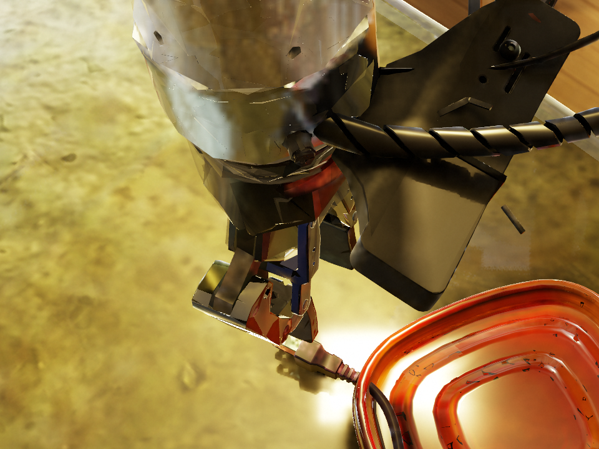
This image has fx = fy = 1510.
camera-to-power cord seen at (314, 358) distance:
31.5 in
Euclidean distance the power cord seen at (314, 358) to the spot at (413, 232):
10.4 in
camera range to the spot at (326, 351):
31.6 in
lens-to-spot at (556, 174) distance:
34.1 in
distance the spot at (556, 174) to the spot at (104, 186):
10.4 in
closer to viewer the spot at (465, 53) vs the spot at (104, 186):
the spot at (465, 53)
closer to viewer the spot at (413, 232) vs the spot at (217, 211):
the spot at (413, 232)
